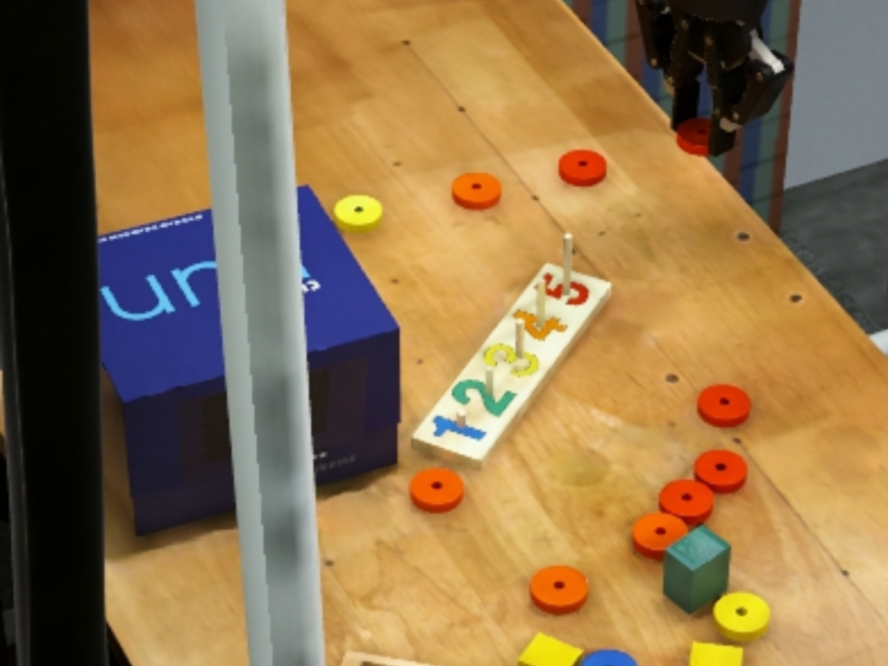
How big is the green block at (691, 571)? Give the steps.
Actual size ≈ 5.6 cm
Opposite edges: (663, 591), (731, 546)
Size in the image = √((731 − 663)² + (591 − 546)²) = 82 px
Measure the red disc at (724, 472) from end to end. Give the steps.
Actual size ≈ 3.7 cm
Opposite edges: (693, 472), (747, 472)
Size in the image = 747 − 693 = 54 px
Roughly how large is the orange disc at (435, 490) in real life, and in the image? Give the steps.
Actual size ≈ 3.6 cm
Opposite edges: (408, 490), (462, 490)
Size in the image = 462 − 408 = 54 px
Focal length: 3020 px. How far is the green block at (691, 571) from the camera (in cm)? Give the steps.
Depth = focal length × actual size / size in the image = 3020 × 5.6 / 82 = 206.2 cm
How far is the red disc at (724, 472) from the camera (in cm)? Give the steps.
Depth = focal length × actual size / size in the image = 3020 × 3.7 / 54 = 206.9 cm
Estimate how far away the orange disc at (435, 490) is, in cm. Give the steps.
Depth = focal length × actual size / size in the image = 3020 × 3.6 / 54 = 201.3 cm
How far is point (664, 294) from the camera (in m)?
2.21
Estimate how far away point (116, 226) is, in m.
2.25
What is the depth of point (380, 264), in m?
2.22
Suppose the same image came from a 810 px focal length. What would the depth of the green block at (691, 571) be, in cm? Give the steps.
Depth = focal length × actual size / size in the image = 810 × 5.6 / 82 = 55.3 cm
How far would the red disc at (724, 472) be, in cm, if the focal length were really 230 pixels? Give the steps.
Depth = focal length × actual size / size in the image = 230 × 3.7 / 54 = 15.8 cm
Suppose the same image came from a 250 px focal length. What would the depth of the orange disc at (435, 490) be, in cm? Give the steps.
Depth = focal length × actual size / size in the image = 250 × 3.6 / 54 = 16.7 cm
